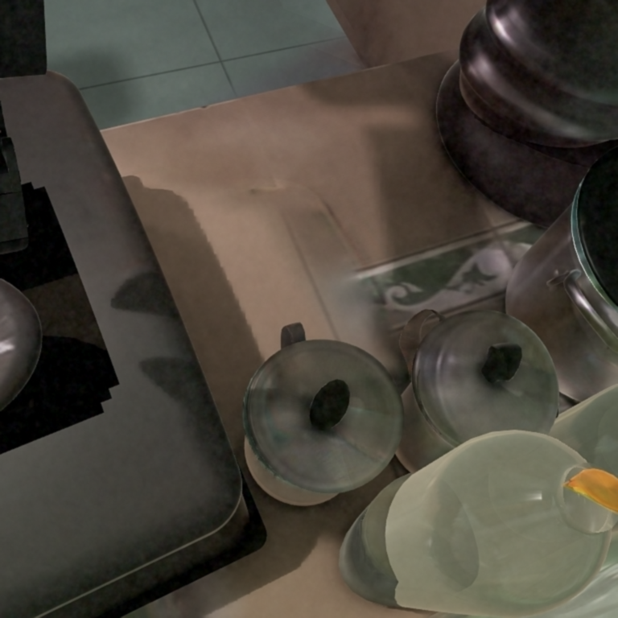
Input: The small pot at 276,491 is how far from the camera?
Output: The range from the camera to the small pot at 276,491 is 51.6 centimeters.
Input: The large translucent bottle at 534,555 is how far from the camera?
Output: The range from the camera to the large translucent bottle at 534,555 is 29.0 centimeters.
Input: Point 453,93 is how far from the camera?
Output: The range from the camera to point 453,93 is 73.0 centimeters.
